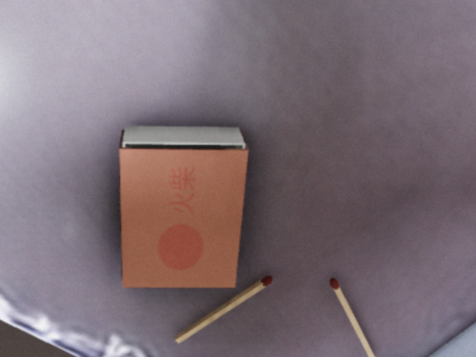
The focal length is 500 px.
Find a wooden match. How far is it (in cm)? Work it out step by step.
Location: (208, 320)
Endpoints: (176, 341), (272, 277)
Span in the image = sqrt((272 - 176)**2 + (341 - 277)**2) = 115 px
Physical span ~ 4.2 cm
Distance from the camera = focal length * physical span / span in the image = 500 * 4.2 / 115 = 18.3 cm
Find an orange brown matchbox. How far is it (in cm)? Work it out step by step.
Location: (200, 205)
Endpoints: (183, 126), (183, 287)
Span in the image = 287 - 126 = 161 px
Physical span ~ 5.0 cm
Distance from the camera = focal length * physical span / span in the image = 500 * 5.0 / 161 = 15.5 cm
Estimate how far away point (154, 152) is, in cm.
13.6
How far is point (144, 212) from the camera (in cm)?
14.4
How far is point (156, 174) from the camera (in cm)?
13.9
